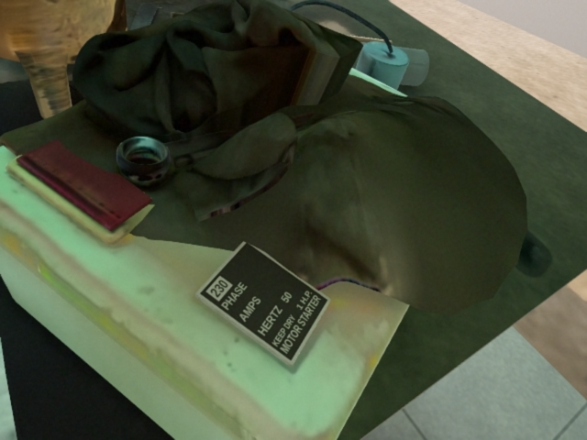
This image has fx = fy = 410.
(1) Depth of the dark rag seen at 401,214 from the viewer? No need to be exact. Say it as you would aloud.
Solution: twenty centimetres
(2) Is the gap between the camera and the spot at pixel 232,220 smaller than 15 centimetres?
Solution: no
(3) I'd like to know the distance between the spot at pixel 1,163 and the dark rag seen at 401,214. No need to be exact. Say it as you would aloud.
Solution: twenty centimetres
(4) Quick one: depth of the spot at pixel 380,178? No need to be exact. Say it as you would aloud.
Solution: twenty centimetres
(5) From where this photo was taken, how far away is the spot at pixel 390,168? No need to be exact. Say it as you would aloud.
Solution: twenty-one centimetres
